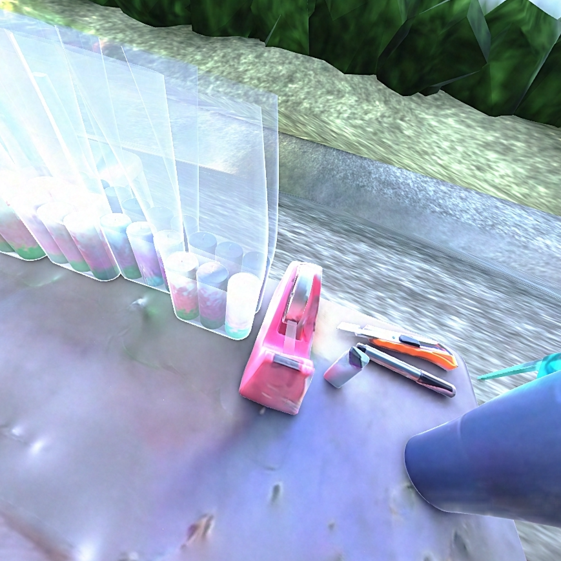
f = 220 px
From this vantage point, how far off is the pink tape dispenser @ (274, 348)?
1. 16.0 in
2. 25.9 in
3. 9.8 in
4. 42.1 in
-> 3. 9.8 in
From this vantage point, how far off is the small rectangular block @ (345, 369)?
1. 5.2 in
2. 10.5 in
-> 2. 10.5 in
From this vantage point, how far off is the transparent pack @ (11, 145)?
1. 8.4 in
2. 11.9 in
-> 1. 8.4 in
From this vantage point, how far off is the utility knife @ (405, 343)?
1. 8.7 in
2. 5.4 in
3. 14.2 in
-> 3. 14.2 in
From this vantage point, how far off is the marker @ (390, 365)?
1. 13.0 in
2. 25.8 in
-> 1. 13.0 in
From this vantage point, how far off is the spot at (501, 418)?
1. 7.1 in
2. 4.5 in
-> 1. 7.1 in
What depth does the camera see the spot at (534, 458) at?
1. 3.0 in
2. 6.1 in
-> 2. 6.1 in
